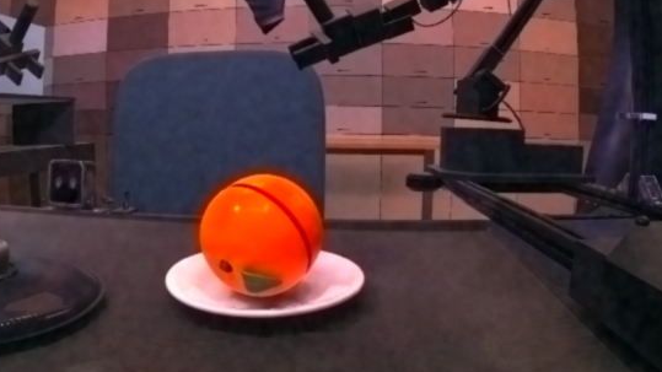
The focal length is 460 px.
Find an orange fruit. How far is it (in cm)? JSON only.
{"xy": [260, 228], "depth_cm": 19.2}
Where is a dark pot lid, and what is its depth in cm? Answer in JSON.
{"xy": [25, 291], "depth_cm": 17.4}
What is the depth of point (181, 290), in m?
0.200
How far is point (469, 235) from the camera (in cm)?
34.6
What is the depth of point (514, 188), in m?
0.562
